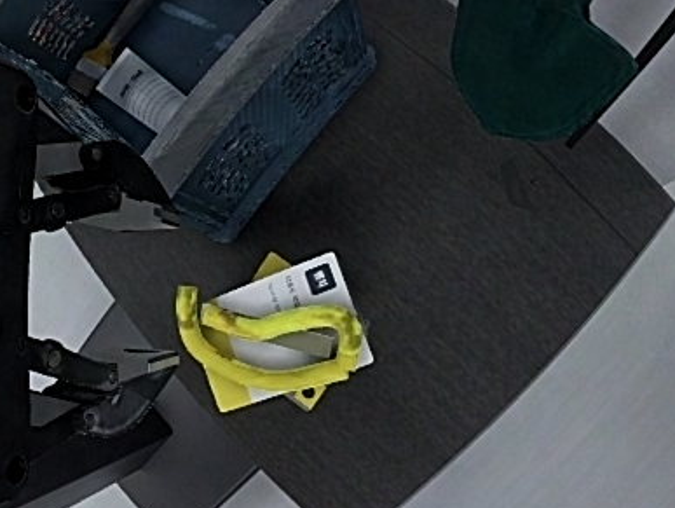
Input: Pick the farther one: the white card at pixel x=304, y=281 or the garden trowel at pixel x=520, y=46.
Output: white card
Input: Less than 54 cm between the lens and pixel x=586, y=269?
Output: yep
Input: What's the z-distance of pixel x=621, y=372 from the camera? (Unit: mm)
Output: 1051
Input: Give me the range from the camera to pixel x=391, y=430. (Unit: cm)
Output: 32.9
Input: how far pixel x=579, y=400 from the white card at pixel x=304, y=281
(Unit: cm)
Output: 110.6
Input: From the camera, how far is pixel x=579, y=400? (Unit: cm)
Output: 106.5
